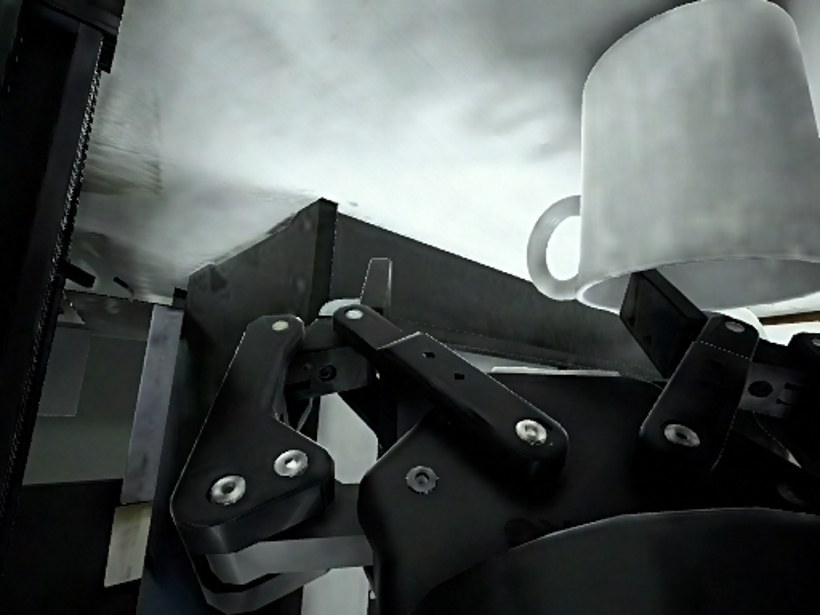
Q1. Tool tip moves 400 millimeters along its heading. Still short of the surface at x=521, y=244 afterwards? Write 1 for yes and 0 for no.
A1. 0

Q2. how far sideways is the surface at x=521, y=244 from the tool tip
A2. Roughly 45 millimeters right.

Q3. In the camera on the hand, the surface at x=289, y=162 is how much up or down from the gripper center line?
A3. 24 millimeters up relative to the gripper axis.

Q4. Is the surface at x=289, y=162 positioned to the left or right of the gripper in this frame?
A4. Pretty sure it's left.

